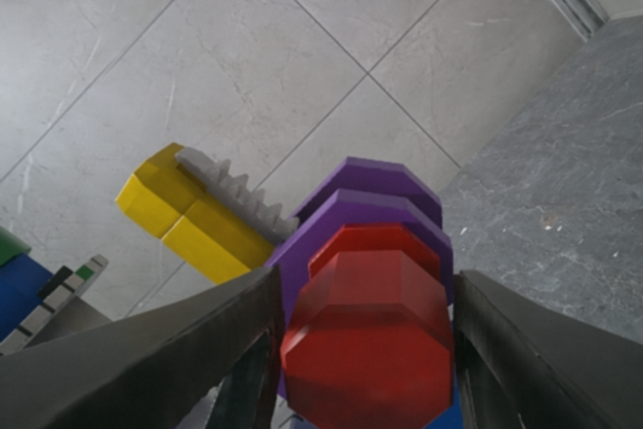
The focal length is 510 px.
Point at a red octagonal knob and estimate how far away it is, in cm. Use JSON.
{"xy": [336, 338], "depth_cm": 9.1}
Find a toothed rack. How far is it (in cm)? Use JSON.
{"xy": [168, 185], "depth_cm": 12.7}
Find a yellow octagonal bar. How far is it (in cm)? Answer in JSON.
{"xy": [201, 241], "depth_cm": 13.3}
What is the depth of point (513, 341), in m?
0.062
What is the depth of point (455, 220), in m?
0.585
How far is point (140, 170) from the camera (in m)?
0.126
